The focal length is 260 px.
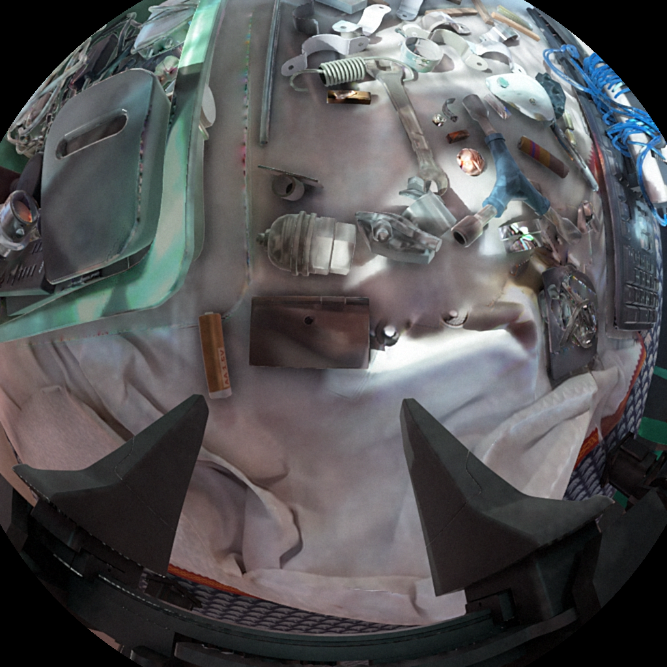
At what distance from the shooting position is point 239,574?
0.131 meters

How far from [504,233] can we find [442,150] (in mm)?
71

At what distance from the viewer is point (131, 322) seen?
0.498 feet

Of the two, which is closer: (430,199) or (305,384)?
(430,199)

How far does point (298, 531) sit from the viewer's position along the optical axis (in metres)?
0.137

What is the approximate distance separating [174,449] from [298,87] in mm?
228

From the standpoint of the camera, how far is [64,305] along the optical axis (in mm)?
83

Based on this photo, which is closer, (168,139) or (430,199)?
(168,139)

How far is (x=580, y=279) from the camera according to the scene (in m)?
0.147

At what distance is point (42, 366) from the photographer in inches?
5.65

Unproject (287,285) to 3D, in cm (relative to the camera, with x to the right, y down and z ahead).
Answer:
(-2.7, -2.8, 15.2)

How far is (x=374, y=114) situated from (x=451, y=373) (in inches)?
7.21

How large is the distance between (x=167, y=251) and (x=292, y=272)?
0.064 metres

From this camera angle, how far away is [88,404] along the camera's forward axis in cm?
14.2

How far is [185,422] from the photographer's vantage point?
0.081 m

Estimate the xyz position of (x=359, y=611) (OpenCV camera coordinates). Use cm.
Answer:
(1.6, 17.3, 9.9)

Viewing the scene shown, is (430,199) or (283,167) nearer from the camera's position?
(430,199)
